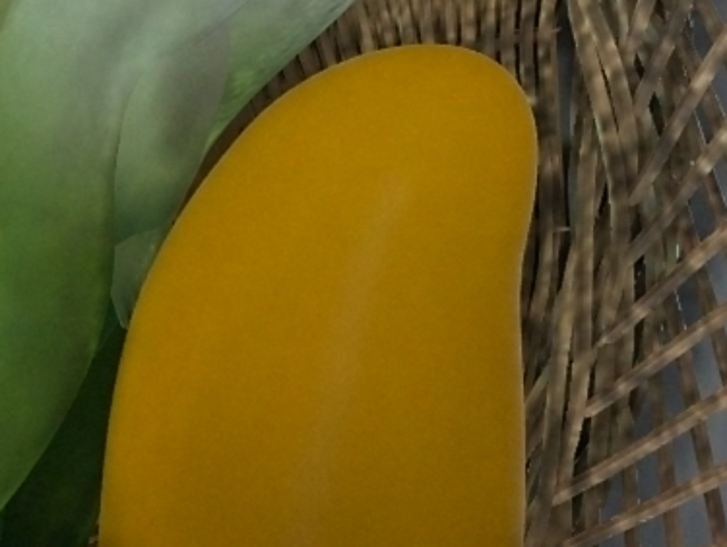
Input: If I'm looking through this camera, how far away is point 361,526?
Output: Close to 0.190 m.
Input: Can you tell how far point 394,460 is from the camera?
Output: Looks like 0.190 m.
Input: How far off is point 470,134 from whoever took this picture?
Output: 0.190 m, roughly.
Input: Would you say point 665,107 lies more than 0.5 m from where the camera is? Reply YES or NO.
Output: NO
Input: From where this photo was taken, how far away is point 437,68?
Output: About 0.193 m.
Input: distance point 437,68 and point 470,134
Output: 0.011 m or so.
